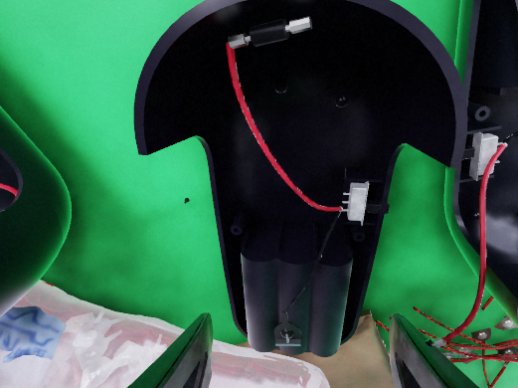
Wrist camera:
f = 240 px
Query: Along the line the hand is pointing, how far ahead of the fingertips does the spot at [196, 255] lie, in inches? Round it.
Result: The remaining forward travel before the fingers are even with the spot at [196, 255] is 1 in.
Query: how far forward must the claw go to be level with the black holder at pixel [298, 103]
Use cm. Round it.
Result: Counting only the direction the gripper points, the black holder at pixel [298, 103] is ahead of the jaw tips by 2 cm.
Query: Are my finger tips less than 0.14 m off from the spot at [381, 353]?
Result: Yes
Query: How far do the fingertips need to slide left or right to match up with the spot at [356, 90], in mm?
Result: To be in line with the spot at [356, 90], the fingertips should slide 18 mm to the right.
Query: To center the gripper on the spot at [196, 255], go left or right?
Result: The side of the gripper that the spot at [196, 255] is on is the left.
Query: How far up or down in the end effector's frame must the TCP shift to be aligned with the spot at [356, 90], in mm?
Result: In gripper coordinates, the vertical correction needed to align with the spot at [356, 90] is 91 mm up.
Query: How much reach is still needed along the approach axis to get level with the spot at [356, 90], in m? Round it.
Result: Ignoring sideways offset, the spot at [356, 90] is ahead of the fingertips along the tool axis by 0.01 m.
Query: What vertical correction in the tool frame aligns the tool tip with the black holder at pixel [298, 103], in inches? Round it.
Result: The TCP, moving up or down in gripper coordinates to center on the black holder at pixel [298, 103], needs to go 3 in up.
